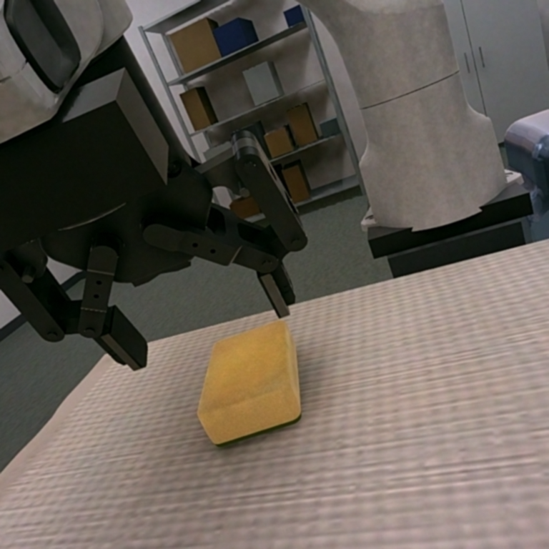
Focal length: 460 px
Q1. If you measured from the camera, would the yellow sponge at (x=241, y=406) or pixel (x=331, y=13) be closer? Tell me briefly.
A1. Closer: the yellow sponge at (x=241, y=406)

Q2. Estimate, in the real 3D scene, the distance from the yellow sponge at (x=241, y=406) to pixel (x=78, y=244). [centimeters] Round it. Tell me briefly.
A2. approx 16 cm

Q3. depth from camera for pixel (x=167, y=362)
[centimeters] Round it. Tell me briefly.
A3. 48 cm, roughly.

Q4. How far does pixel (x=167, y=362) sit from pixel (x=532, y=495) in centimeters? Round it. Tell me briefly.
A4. Around 36 cm, point to point.

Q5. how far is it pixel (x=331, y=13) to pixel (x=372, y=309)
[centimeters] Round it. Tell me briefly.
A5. Close to 30 cm.

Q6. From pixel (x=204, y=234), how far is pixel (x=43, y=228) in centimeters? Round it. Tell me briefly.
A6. I get 9 cm.

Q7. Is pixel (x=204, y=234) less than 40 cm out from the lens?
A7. Yes

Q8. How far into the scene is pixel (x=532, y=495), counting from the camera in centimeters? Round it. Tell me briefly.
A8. Pixel (x=532, y=495) sits about 21 cm away.

